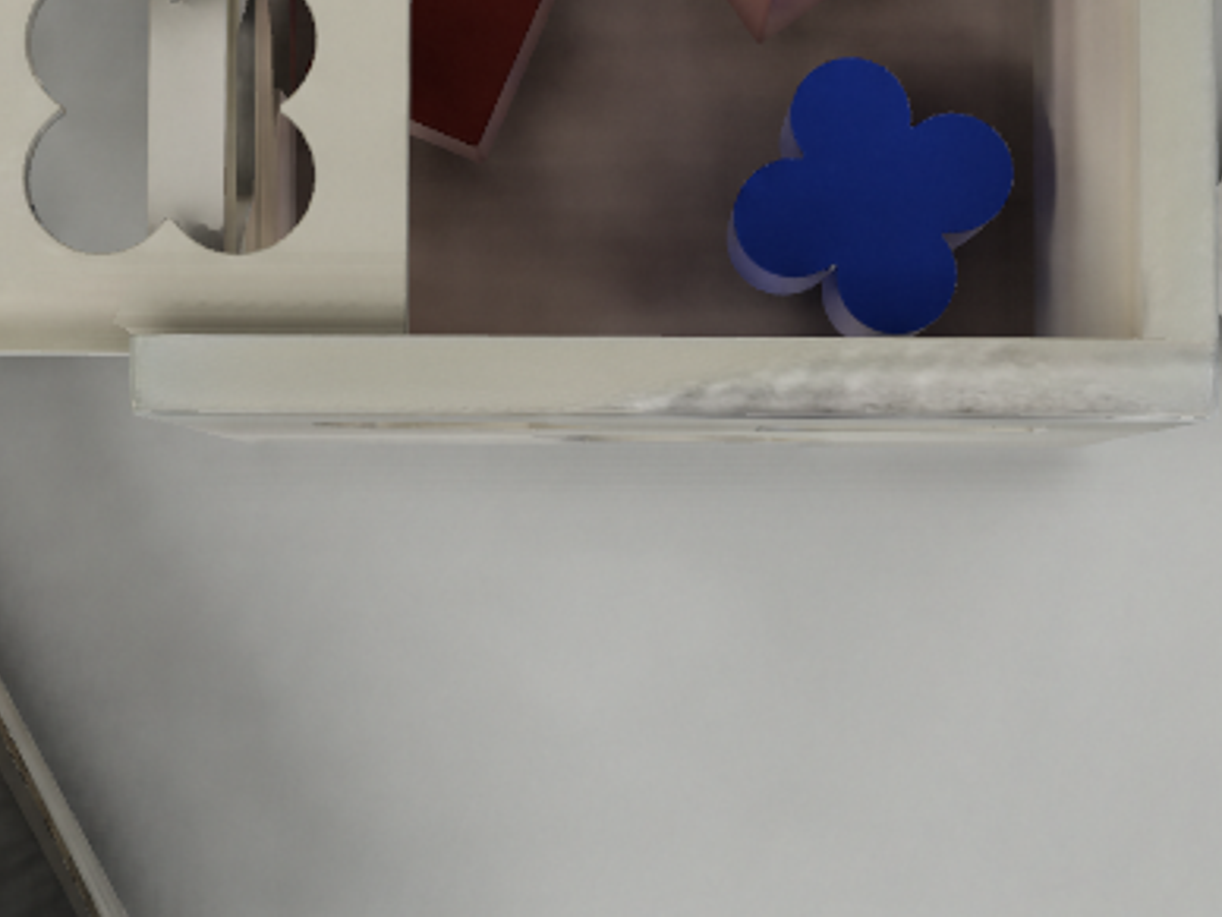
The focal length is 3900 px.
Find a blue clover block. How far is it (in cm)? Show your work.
Pixel: (836, 196)
Edges: (781, 156), (951, 249)
Apparent size = sqrt((951 - 781)^2 + (249 - 156)^2) = 194 px
True size ≈ 2.9 cm
Distance = focal length * true size / apparent size = 3900 * 2.9 / 194 = 58.3 cm
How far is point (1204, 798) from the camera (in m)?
0.630
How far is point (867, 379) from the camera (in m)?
0.496
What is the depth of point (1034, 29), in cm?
62.4
